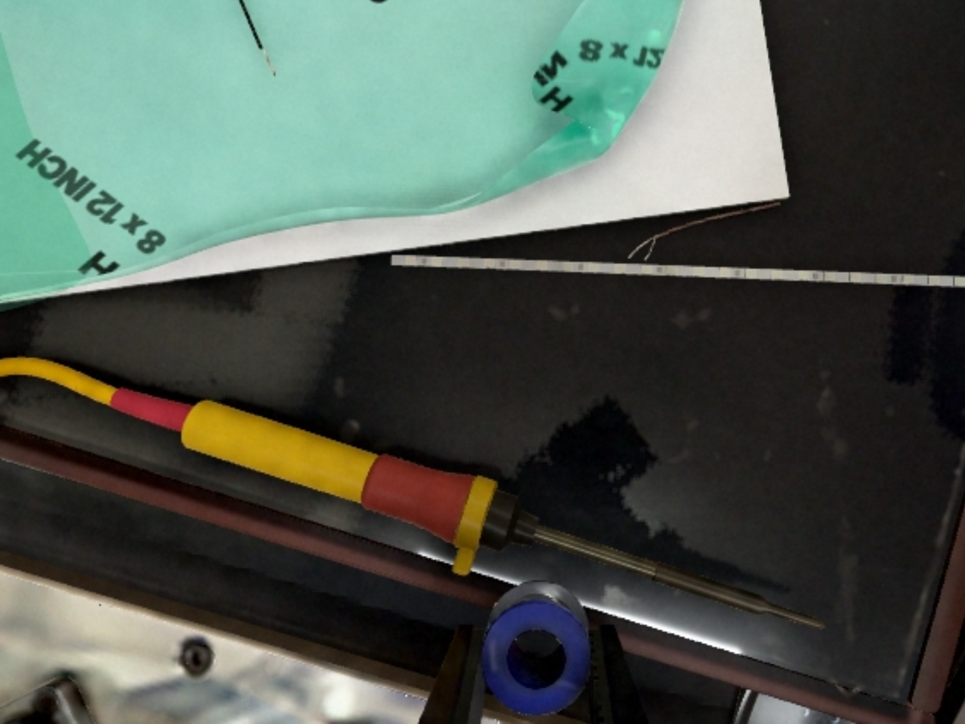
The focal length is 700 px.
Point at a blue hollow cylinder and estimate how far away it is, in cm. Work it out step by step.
Pixel: (522, 694)
Edges: (482, 647), (590, 647)
Size in pixels = 590 - 482 = 108 px
True size ~ 2.9 cm
Distance = focal length * true size / size in pixels = 700 * 2.9 / 108 = 18.8 cm
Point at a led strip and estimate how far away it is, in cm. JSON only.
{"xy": [837, 274], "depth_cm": 22.4}
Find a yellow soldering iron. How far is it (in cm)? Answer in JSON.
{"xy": [384, 486], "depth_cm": 20.4}
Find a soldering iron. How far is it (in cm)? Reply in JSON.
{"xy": [158, 406], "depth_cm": 21.2}
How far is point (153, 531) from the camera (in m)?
0.278
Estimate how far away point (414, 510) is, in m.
0.203
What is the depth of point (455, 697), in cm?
16.2
